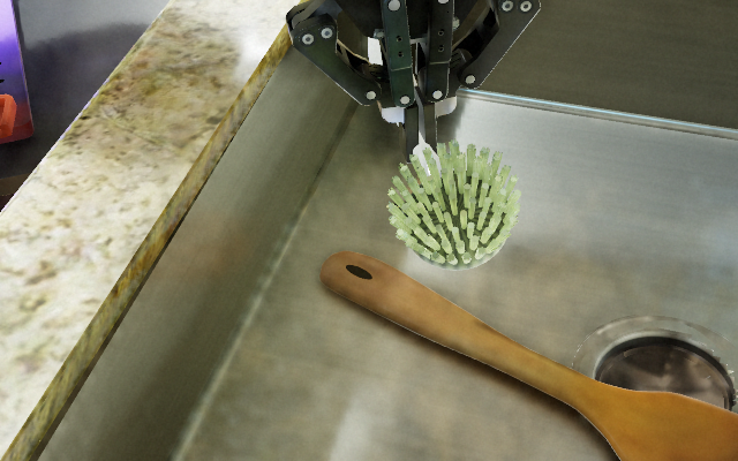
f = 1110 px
Q1. More than 30 centimetres between the camera and the scrubber at (434, 213)? True or false?
A1. true

Q2. What's the depth of the wooden spatula at (358, 281) in this frame, in cm? Roughly is fine. Just the number.
A2. 75

Q3. Which has the lower depth value, the surface at (625, 42) or the surface at (479, 352)?
A3. surface at (479, 352)

Q4. How far does the camera sit from the surface at (571, 172), in cm? Roughly is fine. Just the number.
A4. 84

Q5. What's the camera's distance to the surface at (537, 443), in cm? Roughly is fine. Just the number.
A5. 67

